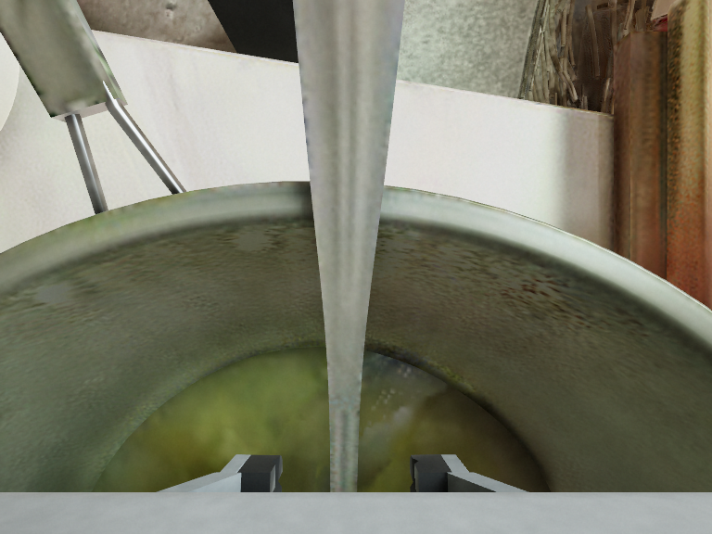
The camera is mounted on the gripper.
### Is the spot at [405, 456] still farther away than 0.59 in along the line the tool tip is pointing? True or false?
true

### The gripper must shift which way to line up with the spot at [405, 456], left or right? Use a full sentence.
The spot at [405, 456] is positioned to the gripper's right.

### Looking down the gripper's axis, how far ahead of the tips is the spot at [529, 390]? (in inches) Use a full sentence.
Looking down the gripper's axis, the fingertips are behind the spot at [529, 390] by 1.0 in.

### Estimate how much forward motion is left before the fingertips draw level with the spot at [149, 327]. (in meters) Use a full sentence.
The approach depth from the fingertips to the spot at [149, 327] is about 0.006 m.

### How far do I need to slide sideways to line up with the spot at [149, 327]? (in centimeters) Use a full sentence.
In the left-right direction, the spot at [149, 327] is displaced from the claw by 7.2 cm left.

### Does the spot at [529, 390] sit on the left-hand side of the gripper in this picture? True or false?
false

